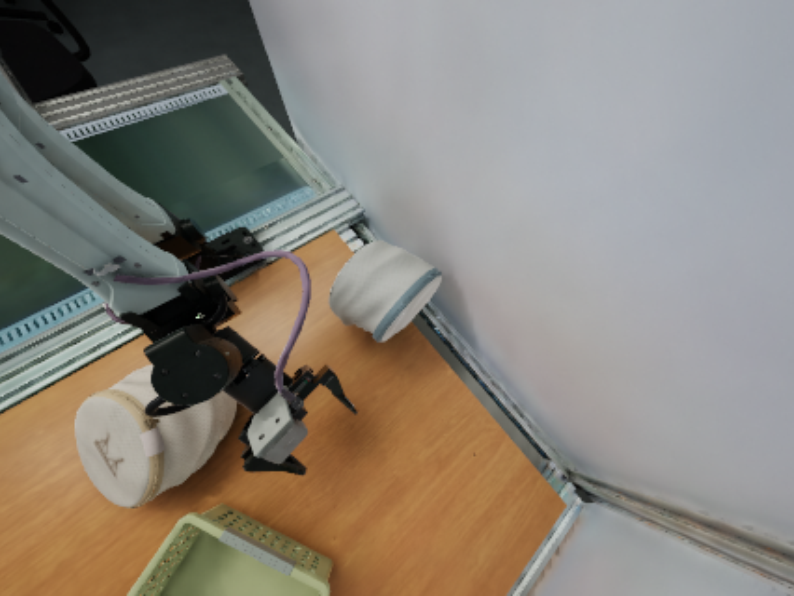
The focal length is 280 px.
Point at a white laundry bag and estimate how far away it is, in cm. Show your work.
Location: (379, 291)
Opposite edges: (358, 327), (406, 251)
Span in pixels = √((406 - 358)² + (327 - 251)²) = 90 px
Real span ≈ 14.4 cm
Depth = focal length · real span / span in pixels = 280 · 14.4 / 90 = 44.8 cm
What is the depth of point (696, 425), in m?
0.27
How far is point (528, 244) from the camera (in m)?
0.30
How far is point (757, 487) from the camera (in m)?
0.26
